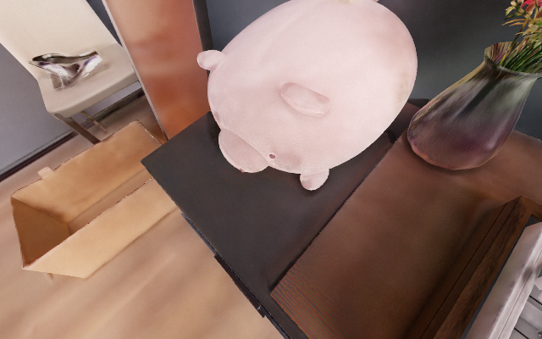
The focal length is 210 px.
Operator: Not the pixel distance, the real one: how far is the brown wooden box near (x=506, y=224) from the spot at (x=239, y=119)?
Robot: approximately 287 millimeters
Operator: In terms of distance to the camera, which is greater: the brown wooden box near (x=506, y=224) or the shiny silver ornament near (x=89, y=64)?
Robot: the shiny silver ornament
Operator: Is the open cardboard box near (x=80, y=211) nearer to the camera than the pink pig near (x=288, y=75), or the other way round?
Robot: the pink pig
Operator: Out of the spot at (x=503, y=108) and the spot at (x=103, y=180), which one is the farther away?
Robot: the spot at (x=103, y=180)
